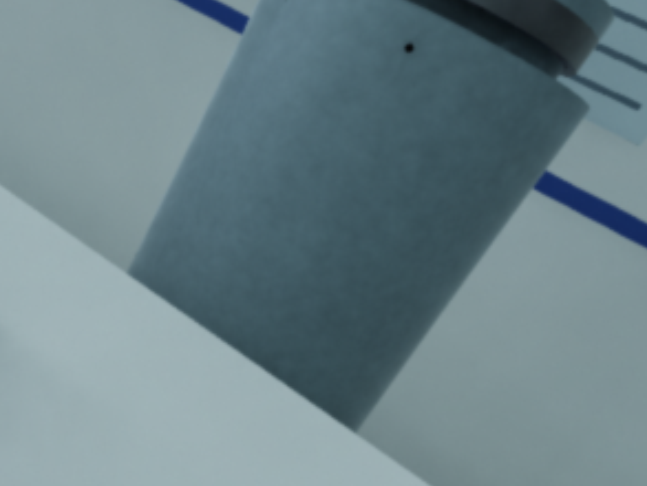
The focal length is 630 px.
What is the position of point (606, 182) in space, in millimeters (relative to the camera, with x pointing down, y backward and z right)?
(-108, -1374, 511)

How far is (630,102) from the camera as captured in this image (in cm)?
134.4

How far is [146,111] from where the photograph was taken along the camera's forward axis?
5.102 feet

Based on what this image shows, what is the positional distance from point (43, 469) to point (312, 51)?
205 millimetres

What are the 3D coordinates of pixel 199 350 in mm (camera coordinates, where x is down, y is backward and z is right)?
(34, -192, -39)

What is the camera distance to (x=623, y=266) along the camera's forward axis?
138.8cm

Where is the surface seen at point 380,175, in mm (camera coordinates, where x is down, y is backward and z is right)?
(-26, -272, 20)

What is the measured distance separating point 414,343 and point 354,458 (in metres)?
0.149

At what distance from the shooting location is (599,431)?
1439mm

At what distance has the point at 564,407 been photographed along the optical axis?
4.747 ft

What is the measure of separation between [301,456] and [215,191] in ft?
0.502

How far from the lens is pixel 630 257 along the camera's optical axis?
54.47 inches

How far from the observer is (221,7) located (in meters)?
1.476

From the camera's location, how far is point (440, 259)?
299 mm

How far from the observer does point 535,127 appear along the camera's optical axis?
0.285 m

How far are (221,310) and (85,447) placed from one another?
0.540 feet
